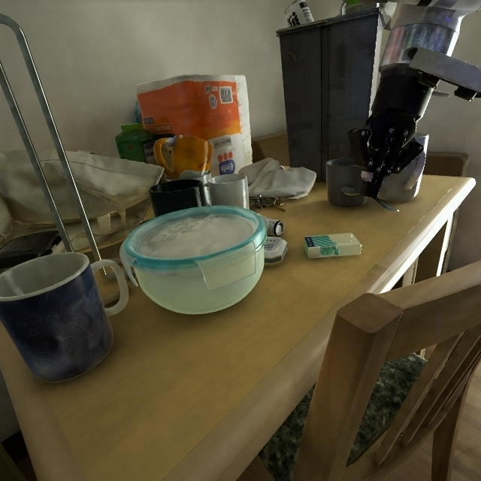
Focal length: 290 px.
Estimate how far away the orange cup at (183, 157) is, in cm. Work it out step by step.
Physical size ≈ 11.6 cm
Edge pixels: (154, 157), (211, 157)
Apparent size = 211 − 154 = 57 px
Depth = focal length × physical size / apparent size = 290 × 11.6 / 57 = 59.0 cm
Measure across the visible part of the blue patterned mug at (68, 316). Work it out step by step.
Physical size ≈ 11.6 cm
Edge pixels: (48, 254), (86, 371)
Apparent size = √((86 − 48)² + (371 − 254)²) = 123 px
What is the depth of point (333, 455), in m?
0.223
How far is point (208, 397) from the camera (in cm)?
23.1
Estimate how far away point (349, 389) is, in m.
0.180
